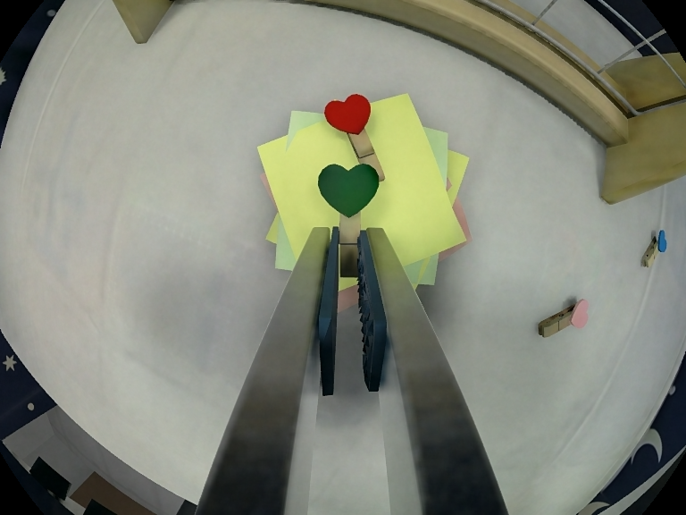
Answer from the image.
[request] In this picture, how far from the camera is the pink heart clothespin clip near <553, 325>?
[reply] 12.4cm, roughly.
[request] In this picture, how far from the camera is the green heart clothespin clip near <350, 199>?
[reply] 8.8cm, roughly.
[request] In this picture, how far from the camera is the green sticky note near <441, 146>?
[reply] 11.6cm, roughly.
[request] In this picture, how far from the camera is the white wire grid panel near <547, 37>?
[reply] 8.5cm, roughly.
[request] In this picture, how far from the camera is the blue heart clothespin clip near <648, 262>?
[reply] 11.8cm, roughly.
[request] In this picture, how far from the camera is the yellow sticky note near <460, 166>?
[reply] 11.8cm, roughly.
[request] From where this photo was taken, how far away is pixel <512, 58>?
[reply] Somewhere near 10.2cm.
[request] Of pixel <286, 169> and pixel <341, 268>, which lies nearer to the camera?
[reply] Pixel <341, 268>, it seems.
